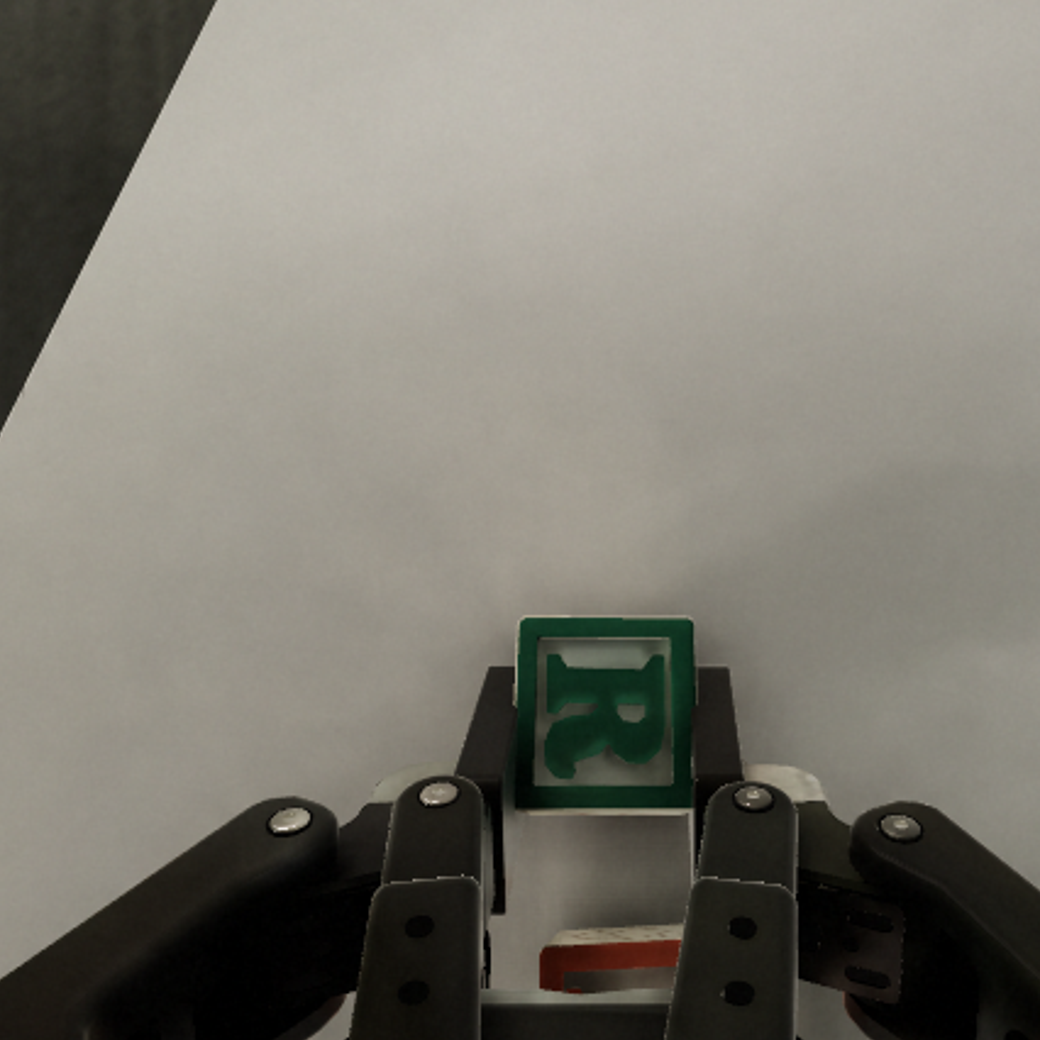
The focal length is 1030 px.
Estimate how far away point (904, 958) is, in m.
0.13
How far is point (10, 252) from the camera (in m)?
1.48
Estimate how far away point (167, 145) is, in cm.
25.9
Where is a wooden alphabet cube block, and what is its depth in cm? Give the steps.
Position in the image: (613, 684)
Endpoints: (606, 617), (606, 815)
Apparent size = 815 - 617 = 198 px
Physical size ≈ 3.0 cm
Distance from the camera = focal length × physical size / apparent size = 1030 × 3.0 / 198 = 15.6 cm
